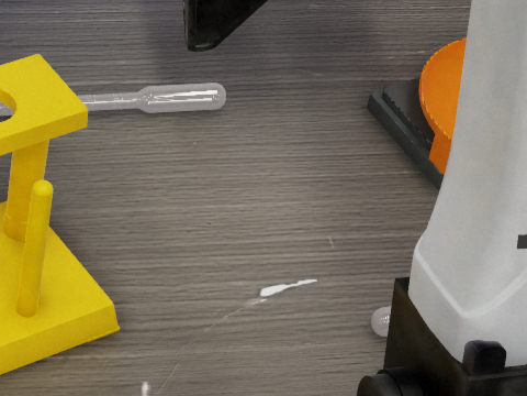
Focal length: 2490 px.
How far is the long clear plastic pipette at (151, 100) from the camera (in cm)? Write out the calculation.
Real span ≈ 1.2 cm
Opposite edges: (151, 85), (152, 113)
Span in pixels = sqrt((152 - 151)^2 + (113 - 85)^2) = 28 px
Distance from the camera = focal length * real span / span in pixels = 2490 * 1.2 / 28 = 106.7 cm
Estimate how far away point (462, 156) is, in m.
0.80
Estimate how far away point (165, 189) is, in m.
1.09
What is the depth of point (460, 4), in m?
1.22
